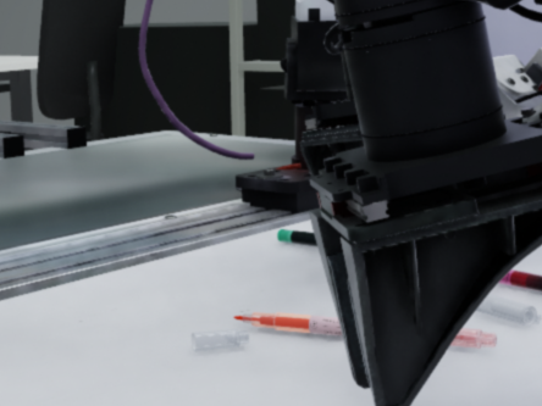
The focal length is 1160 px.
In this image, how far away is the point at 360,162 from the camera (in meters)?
0.486

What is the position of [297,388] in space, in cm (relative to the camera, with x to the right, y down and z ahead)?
(1.2, 9.1, 57.5)

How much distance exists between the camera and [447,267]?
1.566 ft

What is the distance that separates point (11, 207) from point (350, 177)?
0.651 metres

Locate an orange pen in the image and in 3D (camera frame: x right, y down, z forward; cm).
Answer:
[276,321], at (0.3, 6.7, 66.8)

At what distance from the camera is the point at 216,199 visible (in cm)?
109.4

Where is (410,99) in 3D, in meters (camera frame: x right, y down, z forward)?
(0.054, -0.040, 0.461)

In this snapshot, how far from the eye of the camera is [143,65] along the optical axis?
1108mm

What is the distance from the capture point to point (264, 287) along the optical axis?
2.538 feet

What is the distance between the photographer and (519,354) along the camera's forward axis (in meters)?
0.628

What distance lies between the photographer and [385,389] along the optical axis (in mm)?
484

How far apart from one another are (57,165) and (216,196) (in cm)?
30.2

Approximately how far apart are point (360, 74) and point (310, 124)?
34.8cm

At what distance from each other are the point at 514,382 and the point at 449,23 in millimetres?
207

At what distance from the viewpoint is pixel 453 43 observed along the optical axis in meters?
0.458
